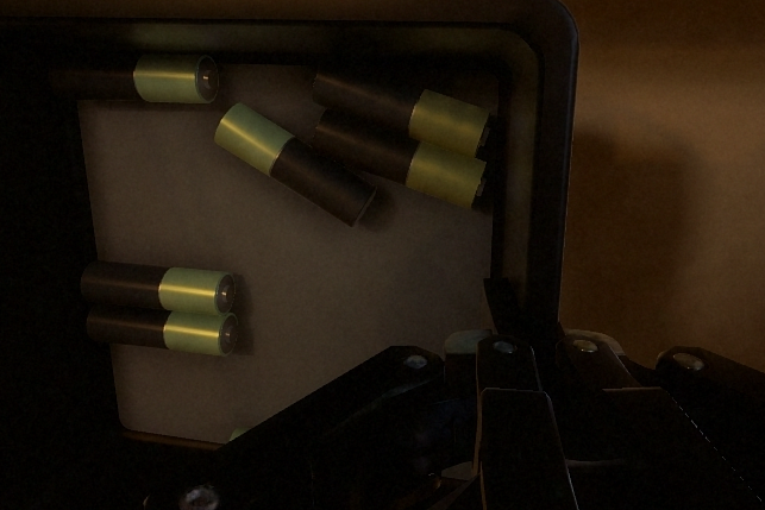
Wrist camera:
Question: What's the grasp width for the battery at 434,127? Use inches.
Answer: 0.5in.

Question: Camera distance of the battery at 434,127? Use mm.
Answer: 167mm.

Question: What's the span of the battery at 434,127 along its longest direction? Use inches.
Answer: 1.9in.

